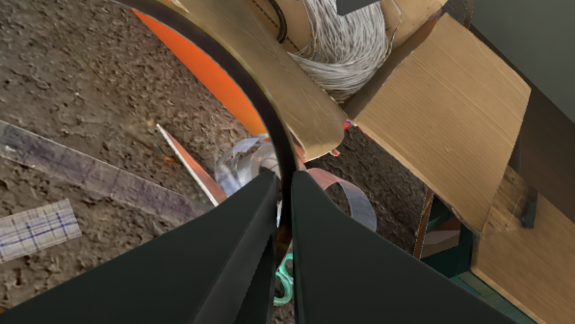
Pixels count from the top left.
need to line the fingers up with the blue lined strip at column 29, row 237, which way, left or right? Left.
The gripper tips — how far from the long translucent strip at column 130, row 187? ~301 millimeters.
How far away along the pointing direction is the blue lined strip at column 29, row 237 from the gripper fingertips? ~163 millimeters.
